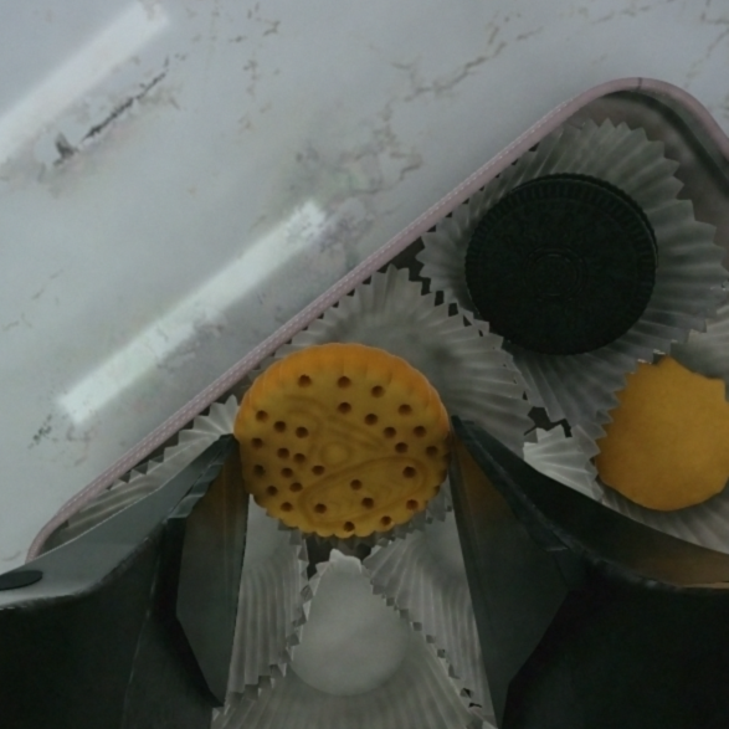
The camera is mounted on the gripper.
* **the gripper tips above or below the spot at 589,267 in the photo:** Below.
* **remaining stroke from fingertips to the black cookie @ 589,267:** 3.6 cm.
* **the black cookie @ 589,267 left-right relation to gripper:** Right.
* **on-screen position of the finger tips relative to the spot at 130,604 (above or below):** Above.
